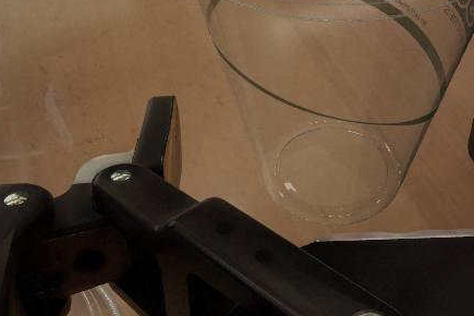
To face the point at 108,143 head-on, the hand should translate 8 cm to the left and 4 cm down.
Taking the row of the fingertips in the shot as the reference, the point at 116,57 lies above it.
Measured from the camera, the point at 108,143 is 22 cm away.
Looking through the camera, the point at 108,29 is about 28 cm away.
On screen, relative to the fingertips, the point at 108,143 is lower.
